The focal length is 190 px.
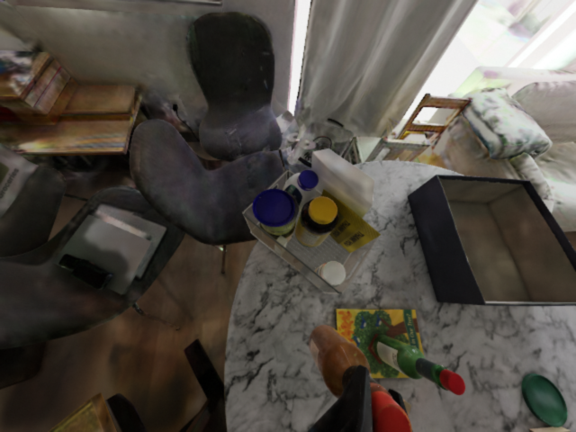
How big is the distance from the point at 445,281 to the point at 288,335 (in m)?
0.389

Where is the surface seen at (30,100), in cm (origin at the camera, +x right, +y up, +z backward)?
(-115.4, 51.8, -84.2)

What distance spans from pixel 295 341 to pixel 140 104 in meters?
1.531

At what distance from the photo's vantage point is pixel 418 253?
0.518m

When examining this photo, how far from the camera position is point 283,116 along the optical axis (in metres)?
1.063

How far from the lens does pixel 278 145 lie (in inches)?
39.31

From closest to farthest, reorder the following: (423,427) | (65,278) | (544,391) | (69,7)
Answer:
(423,427) < (544,391) < (65,278) < (69,7)

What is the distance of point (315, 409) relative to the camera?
370 millimetres

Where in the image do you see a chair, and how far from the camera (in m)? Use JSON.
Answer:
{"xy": [222, 63], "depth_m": 0.972}

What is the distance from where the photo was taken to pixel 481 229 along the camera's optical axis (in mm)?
561

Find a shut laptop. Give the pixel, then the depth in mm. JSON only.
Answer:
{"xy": [97, 242], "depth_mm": 726}

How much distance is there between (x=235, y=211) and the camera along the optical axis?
34.24 inches

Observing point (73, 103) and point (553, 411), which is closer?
point (553, 411)

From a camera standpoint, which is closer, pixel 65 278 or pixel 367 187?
pixel 367 187

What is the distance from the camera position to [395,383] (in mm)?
397

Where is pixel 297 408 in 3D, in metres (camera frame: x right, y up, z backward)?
(0.019, -0.377, -0.369)

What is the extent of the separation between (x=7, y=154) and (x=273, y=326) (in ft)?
3.915

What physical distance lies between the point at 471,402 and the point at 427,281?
0.795 feet

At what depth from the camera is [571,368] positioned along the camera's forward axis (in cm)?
43.5
